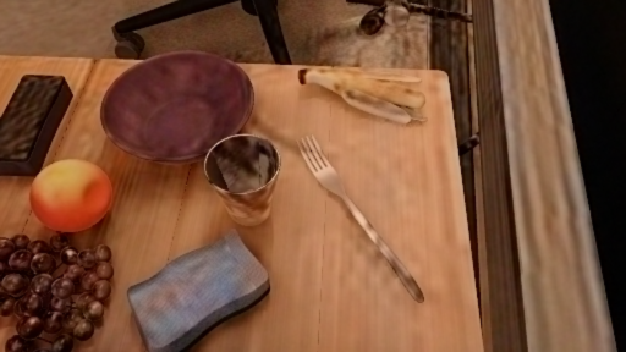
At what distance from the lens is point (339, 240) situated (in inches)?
21.15

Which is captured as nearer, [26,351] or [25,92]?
[26,351]

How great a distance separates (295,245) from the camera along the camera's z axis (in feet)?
1.753

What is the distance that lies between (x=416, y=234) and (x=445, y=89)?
0.212m

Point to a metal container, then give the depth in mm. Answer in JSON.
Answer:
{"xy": [248, 159], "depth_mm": 538}

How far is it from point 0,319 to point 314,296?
0.286 m

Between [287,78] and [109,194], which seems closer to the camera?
[109,194]

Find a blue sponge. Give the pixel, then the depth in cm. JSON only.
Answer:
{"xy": [201, 306], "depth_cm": 46.4}

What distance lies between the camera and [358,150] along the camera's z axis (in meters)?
0.605

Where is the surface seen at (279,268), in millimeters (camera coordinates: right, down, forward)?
(-32, 89, 519)

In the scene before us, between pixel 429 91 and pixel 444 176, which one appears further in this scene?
pixel 429 91

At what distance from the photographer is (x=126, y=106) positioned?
2.015 ft

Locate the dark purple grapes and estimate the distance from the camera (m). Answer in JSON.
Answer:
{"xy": [99, 276], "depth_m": 0.500}

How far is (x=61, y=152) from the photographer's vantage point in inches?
23.89

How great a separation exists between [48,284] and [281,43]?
2.764 ft

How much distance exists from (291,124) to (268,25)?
2.191 feet

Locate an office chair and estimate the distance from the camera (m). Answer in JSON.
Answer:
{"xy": [125, 33], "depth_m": 1.311}

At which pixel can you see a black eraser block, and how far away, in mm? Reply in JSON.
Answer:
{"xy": [22, 133], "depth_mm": 580}

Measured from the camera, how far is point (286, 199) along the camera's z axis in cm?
56.7

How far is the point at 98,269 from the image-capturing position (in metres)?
0.500

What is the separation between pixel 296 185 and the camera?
0.578m

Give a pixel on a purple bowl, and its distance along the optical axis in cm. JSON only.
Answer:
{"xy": [157, 125], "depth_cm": 62.3}

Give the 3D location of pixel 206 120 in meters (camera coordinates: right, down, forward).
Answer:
(-0.124, -0.065, 0.627)
